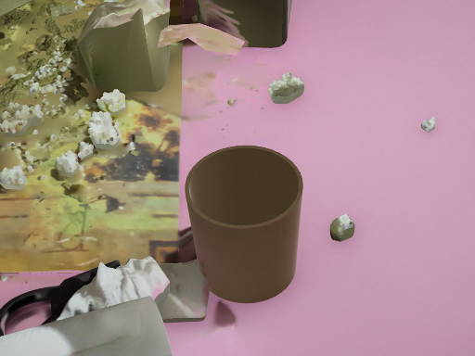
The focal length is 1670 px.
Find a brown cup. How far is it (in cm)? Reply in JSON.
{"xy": [237, 260], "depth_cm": 118.0}
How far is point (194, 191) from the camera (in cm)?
120.3
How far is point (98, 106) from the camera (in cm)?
136.4
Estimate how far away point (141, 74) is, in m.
1.371
